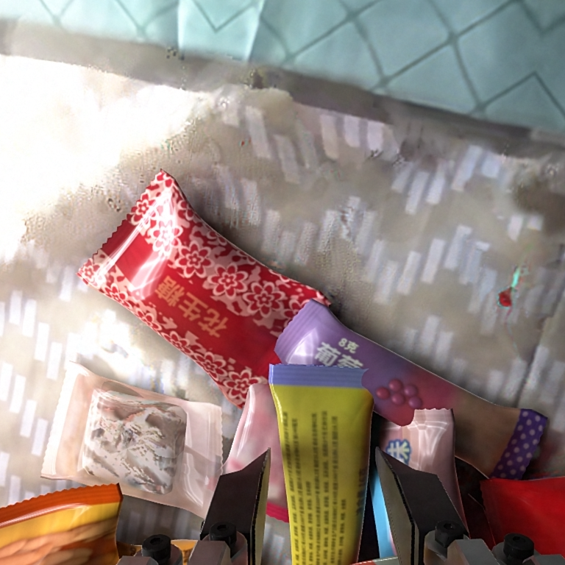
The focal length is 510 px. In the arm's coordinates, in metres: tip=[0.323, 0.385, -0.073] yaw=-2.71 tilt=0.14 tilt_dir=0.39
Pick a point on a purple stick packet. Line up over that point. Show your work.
Purple stick packet: pixel (328, 343)
Spot straight below the gripper: (326, 441)
Offset right in the picture ≈ 0.002 m
Offset up in the picture ≈ 0.037 m
Picture right, in the arm's axes = (cos(yaw), sin(yaw)) = (cos(-2.71), sin(-2.71)) = (-0.908, -0.418)
Picture up, in the arm's axes = (-sin(yaw), cos(yaw)) = (0.418, -0.908)
Move = offset right * picture right + offset up * picture up = 0.002 * (-0.908, -0.418) + 0.037 * (0.418, -0.908) = (0.014, -0.034) m
Target = tip + move = (0.323, 0.385) + (0.014, -0.034) = (0.337, 0.351) m
Length of the move = sqrt(0.014^2 + (-0.034)^2) = 0.037 m
Lined up to begin with (within 0.02 m)? 0.037 >= 0.02, so no
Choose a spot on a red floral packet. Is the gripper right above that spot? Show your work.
Red floral packet: pixel (256, 304)
Spot straight below the gripper: (326, 441)
Offset right in the picture ≈ -0.023 m
Offset up in the picture ≈ 0.050 m
Picture right, in the arm's axes = (cos(yaw), sin(yaw)) = (cos(-2.71), sin(-2.71)) = (-0.908, -0.418)
Picture up, in the arm's axes = (-sin(yaw), cos(yaw)) = (0.418, -0.908)
Move = offset right * picture right + offset up * picture up = -0.023 * (-0.908, -0.418) + 0.050 * (0.418, -0.908) = (0.042, -0.036) m
Target = tip + move = (0.323, 0.385) + (0.042, -0.036) = (0.365, 0.349) m
Length of the move = sqrt(0.042^2 + (-0.036)^2) = 0.055 m
Lined up (within 0.02 m)? 0.055 >= 0.02, so no
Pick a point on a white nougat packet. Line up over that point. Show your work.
White nougat packet: pixel (118, 438)
Spot straight below the gripper: (326, 441)
Offset right in the picture ≈ -0.076 m
Offset up in the picture ≈ -0.001 m
Picture right, in the arm's axes = (cos(yaw), sin(yaw)) = (cos(-2.71), sin(-2.71)) = (-0.908, -0.418)
Picture up, in the arm's axes = (-sin(yaw), cos(yaw)) = (0.418, -0.908)
Move = offset right * picture right + offset up * picture up = -0.076 * (-0.908, -0.418) + (-0.001) * (0.418, -0.908) = (0.069, 0.033) m
Target = tip + move = (0.323, 0.385) + (0.069, 0.033) = (0.392, 0.418) m
Length of the move = sqrt(0.069^2 + 0.033^2) = 0.076 m
Lined up to begin with (within 0.02 m)? 0.076 >= 0.02, so no
